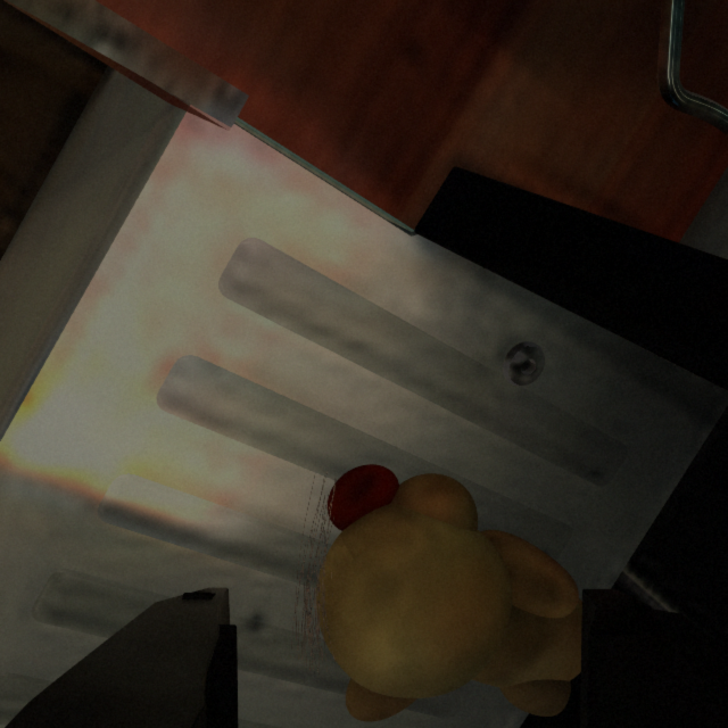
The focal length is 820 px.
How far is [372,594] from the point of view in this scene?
113mm

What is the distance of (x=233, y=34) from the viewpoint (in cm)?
9.9

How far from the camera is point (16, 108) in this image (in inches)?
7.00

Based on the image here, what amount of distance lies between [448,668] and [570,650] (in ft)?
0.125

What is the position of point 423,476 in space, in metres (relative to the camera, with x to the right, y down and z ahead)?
(0.009, 0.018, 0.128)

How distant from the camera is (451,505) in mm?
122

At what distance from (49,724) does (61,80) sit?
147 mm

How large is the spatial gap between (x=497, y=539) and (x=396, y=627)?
0.027 m

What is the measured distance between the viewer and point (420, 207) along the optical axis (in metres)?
0.118

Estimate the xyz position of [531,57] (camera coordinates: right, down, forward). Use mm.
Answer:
(24, -43, 116)

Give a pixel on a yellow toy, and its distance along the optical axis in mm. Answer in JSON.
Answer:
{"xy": [487, 623], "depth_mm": 115}

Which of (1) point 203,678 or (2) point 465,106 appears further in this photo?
(2) point 465,106

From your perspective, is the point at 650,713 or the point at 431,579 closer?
the point at 650,713

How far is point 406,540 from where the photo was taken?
0.117 metres

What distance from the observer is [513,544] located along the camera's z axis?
0.434 feet

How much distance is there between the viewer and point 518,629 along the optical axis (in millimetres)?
134

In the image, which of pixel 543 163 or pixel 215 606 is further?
pixel 543 163
